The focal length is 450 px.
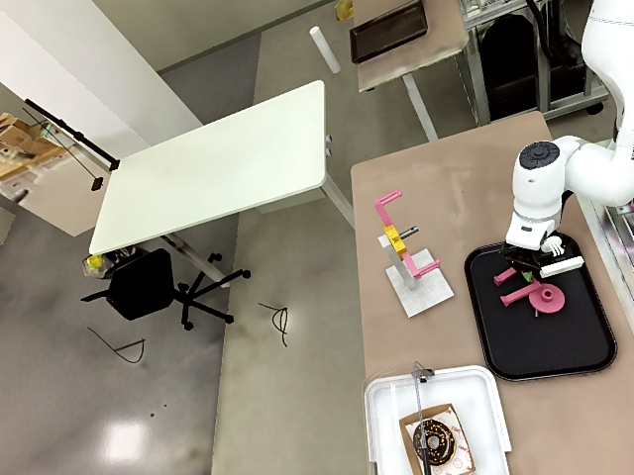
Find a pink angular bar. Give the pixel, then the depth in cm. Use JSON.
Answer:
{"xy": [535, 287], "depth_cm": 104.6}

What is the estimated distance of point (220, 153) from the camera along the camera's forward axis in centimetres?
185.5

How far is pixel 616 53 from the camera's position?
2.382 ft

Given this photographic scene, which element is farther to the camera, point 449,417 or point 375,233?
point 375,233

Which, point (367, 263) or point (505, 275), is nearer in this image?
point (505, 275)

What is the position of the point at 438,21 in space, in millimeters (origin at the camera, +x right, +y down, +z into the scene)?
(448, -798, 1646)

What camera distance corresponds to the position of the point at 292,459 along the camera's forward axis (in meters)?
2.021

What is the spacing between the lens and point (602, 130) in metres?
2.180

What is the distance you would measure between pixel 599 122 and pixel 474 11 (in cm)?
95.6

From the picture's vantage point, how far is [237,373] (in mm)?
2365

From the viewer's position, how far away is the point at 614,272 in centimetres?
113.9

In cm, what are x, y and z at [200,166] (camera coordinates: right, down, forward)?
(-48.7, -29.6, 186.8)

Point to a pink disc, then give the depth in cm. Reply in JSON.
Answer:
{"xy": [545, 305], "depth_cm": 103.0}

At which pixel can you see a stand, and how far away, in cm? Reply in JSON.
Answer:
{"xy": [409, 292], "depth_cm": 119.5}

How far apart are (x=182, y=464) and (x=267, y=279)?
1.038m

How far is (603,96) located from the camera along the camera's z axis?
2.116 m

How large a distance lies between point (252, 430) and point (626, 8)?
2122mm

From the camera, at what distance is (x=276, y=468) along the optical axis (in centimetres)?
203.1

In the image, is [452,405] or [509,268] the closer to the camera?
[452,405]

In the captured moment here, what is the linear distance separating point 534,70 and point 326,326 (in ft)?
5.210
